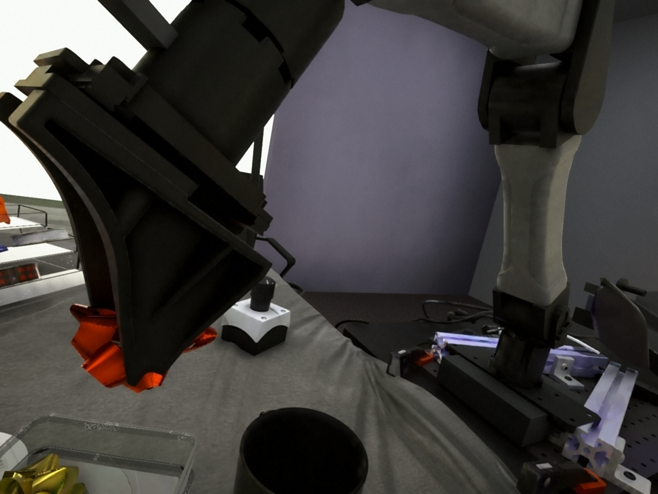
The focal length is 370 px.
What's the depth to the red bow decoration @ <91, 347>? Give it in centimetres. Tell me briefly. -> The red bow decoration @ <91, 347> sits 16.0 centimeters from the camera.
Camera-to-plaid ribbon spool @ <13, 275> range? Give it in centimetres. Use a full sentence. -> Along the camera's viewing axis, the plaid ribbon spool @ <13, 275> is 49.9 centimeters out.
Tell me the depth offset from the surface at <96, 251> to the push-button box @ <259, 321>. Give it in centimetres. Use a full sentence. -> The camera's distance to the push-button box @ <259, 321> is greater than its distance to the surface at <96, 251> by 35.0 centimeters.
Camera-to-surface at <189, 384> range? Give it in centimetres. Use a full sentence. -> From the look of it, the surface at <189, 384> is 44.3 centimeters from the camera.
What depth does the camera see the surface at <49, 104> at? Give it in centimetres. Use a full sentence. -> The range from the camera to the surface at <49, 104> is 9.6 centimeters.
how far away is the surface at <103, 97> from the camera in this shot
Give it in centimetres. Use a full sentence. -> From the viewpoint of this photo, the surface at <103, 97> is 10.7 centimeters away.
